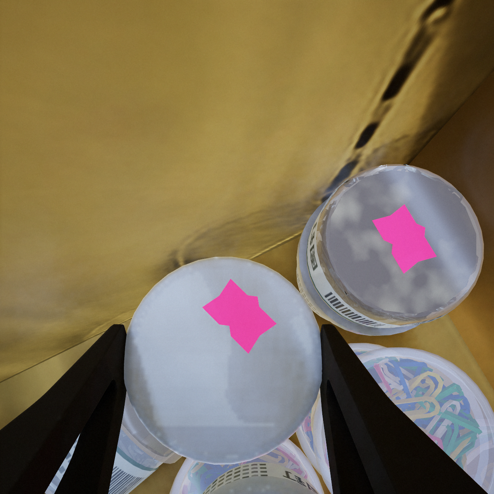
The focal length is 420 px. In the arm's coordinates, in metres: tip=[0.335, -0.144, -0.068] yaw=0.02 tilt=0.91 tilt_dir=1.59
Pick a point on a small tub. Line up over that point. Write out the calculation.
Small tub: pixel (427, 259)
Where the gripper would land: (225, 337)
Gap right in the image ~ 0.062 m
Gap up in the image ~ 0.023 m
Image right, in the arm's axes = (cos(yaw), sin(yaw)) = (cos(0.02), sin(0.02)) = (1.000, 0.020)
Image up, in the arm's axes = (-sin(yaw), cos(yaw)) = (-0.020, 1.000)
Move = gap right * image right + gap up * image up = 0.062 * (1.000, 0.020) + 0.023 * (-0.020, 1.000) = (0.062, 0.024) m
Target = tip + move = (0.335, -0.144) + (0.062, 0.024) = (0.397, -0.120) m
Distance to move = sqrt(0.062**2 + 0.024**2) = 0.066 m
Lined up before the move (within 0.02 m)? 0.066 >= 0.02, so no
